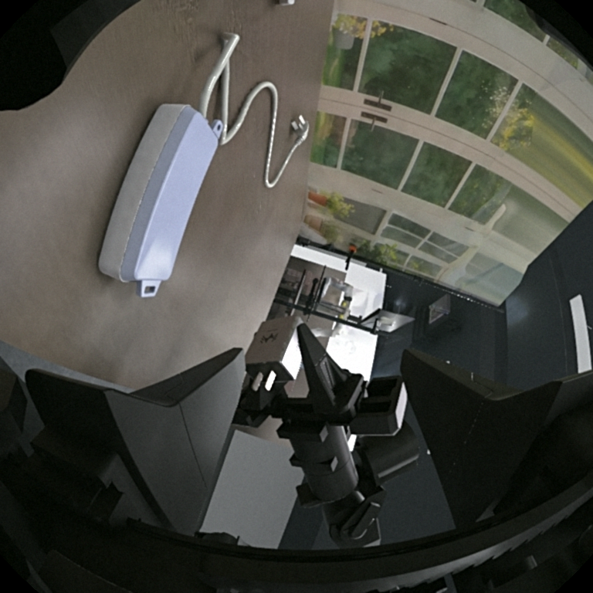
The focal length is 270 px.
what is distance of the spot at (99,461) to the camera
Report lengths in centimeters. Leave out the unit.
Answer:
3.4
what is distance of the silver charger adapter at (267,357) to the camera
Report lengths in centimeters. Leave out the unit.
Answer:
20.5
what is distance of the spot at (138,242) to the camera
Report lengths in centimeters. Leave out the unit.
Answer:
12.8
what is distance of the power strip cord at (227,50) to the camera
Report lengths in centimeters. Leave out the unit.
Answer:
12.2
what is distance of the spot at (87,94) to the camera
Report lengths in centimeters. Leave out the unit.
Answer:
7.4
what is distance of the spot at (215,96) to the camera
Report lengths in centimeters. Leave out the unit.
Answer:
17.9
